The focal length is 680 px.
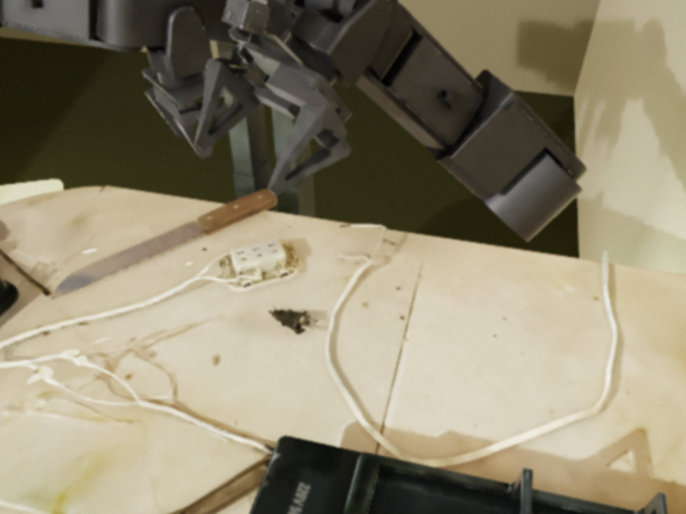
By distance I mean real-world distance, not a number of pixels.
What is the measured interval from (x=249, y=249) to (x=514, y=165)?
349 millimetres

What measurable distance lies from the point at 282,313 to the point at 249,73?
1.851ft

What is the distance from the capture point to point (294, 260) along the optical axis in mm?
892

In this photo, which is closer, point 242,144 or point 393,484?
point 393,484

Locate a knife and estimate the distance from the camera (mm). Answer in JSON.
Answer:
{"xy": [103, 269], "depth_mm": 878}

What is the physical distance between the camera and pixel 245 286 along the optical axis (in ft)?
2.797

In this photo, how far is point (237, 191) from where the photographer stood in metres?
1.357

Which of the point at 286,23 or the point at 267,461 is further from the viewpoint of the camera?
the point at 286,23

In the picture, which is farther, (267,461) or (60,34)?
(60,34)

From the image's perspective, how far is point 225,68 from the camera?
2.015 feet

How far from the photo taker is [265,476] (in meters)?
0.606

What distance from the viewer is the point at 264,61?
24.07 inches

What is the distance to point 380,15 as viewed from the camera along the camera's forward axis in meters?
0.598

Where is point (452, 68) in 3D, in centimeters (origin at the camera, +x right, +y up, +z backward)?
(11.0, 19.0, -68.2)

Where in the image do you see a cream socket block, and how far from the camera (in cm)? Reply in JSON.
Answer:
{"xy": [267, 253], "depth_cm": 86.8}

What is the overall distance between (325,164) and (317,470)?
27.5 cm

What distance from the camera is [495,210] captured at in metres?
0.762

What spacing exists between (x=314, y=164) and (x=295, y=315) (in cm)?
26.0

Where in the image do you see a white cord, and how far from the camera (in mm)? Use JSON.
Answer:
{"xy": [46, 372], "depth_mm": 707}

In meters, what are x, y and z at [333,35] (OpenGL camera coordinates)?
(-0.008, 0.188, -0.575)
